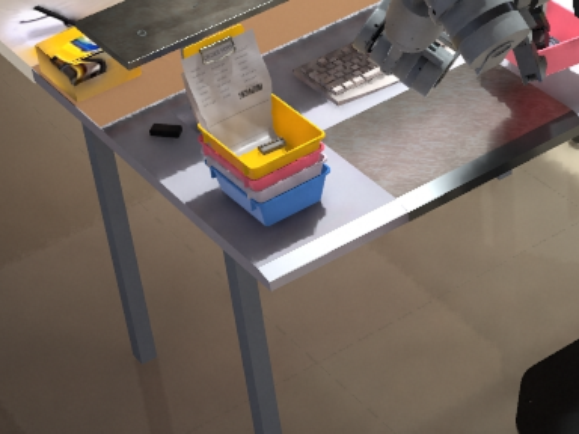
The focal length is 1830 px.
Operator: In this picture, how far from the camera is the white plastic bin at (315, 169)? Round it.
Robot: about 3.2 meters
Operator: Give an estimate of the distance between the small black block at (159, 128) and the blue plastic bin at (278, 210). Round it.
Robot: about 0.4 meters
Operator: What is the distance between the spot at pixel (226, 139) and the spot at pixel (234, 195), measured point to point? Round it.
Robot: about 0.1 meters
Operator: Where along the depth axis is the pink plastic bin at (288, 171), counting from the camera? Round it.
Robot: about 3.1 meters
